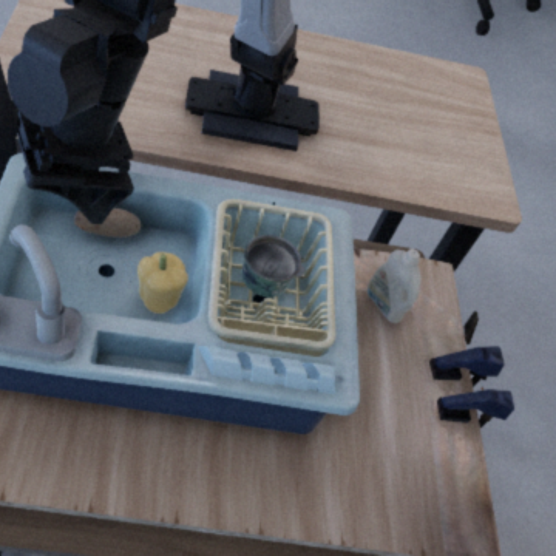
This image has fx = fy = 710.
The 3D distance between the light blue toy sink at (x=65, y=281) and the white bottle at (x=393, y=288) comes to 36.9 cm.
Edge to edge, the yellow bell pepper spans 4.9 cm.
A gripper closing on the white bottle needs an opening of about 5.7 cm.
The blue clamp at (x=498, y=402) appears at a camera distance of 75.0 cm.
